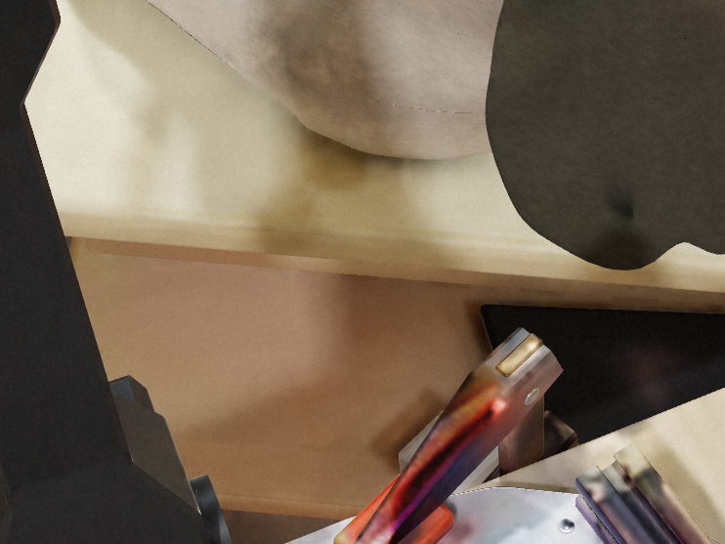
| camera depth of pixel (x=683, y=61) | 4.4 feet |
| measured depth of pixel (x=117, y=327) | 6.3 feet |
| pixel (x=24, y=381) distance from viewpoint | 3.0 feet |
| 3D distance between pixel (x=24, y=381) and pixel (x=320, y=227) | 2.2 feet |
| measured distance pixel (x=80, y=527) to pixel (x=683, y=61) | 1.5 feet |
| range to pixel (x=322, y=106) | 5.1 feet |
